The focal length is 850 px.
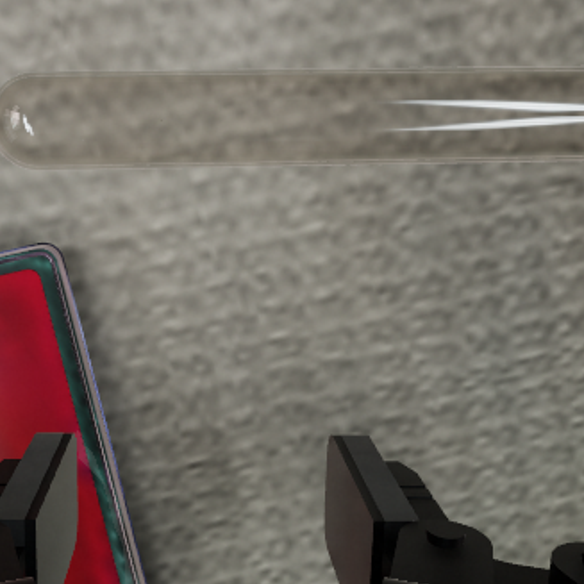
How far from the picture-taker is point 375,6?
18.6cm

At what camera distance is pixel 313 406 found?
200 mm

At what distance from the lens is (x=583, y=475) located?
214 mm

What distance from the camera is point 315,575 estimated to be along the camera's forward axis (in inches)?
8.17

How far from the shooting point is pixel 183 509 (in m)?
0.199

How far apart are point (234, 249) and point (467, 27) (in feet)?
0.231

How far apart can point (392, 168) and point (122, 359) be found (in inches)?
2.93

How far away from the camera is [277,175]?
18.9 cm

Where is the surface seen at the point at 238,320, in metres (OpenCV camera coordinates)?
(-0.012, 0.006, 0.193)

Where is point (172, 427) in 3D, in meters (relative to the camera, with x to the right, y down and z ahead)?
(-0.028, 0.031, 0.195)

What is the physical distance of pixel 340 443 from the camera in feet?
0.490

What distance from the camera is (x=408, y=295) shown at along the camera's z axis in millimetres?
199

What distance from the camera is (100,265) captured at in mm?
186

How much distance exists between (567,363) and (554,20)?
7.9 centimetres

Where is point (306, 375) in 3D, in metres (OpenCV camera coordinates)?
(0.003, 0.019, 0.198)

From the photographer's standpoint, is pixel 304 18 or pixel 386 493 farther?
pixel 304 18

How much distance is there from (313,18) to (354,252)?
5.2 cm

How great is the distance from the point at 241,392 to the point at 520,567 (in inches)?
3.52
